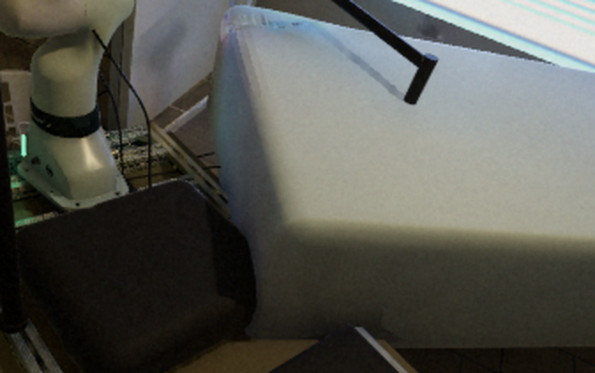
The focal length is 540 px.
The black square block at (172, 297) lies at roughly 809 millimeters from the camera.
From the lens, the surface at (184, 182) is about 1037 millimeters away.
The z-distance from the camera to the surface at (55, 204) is 992 millimeters.
